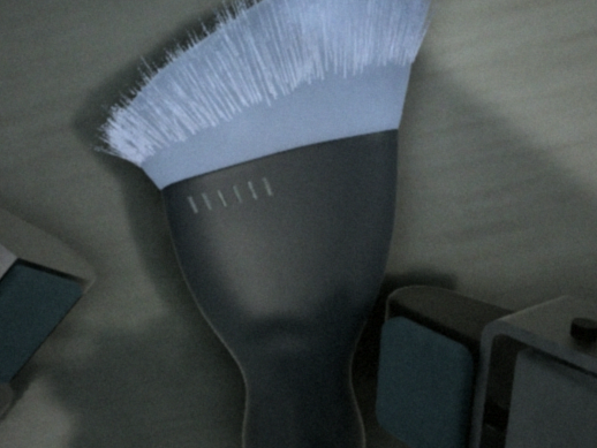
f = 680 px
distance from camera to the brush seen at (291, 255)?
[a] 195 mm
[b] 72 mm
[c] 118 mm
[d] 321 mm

[c]

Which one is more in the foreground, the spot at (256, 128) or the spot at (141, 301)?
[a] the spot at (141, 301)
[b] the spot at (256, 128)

[b]

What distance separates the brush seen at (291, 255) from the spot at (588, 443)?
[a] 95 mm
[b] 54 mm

[b]

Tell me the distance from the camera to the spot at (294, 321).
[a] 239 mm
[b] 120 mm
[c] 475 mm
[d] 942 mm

[b]

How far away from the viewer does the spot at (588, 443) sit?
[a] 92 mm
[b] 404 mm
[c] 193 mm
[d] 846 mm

[a]

